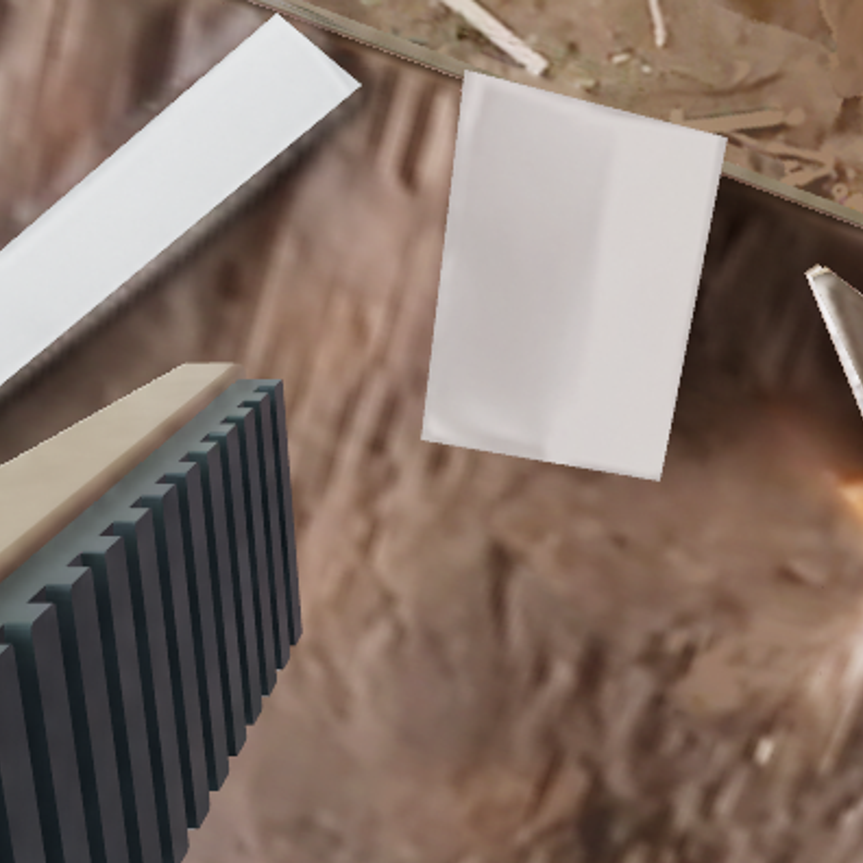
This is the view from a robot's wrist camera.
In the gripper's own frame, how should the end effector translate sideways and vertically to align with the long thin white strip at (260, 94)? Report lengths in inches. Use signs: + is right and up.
(-1.5, 1.1)

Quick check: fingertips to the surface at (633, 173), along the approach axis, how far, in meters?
0.054

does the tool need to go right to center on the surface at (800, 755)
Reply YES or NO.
YES.

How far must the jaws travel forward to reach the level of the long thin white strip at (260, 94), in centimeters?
5.8

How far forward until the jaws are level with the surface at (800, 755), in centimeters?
6.1

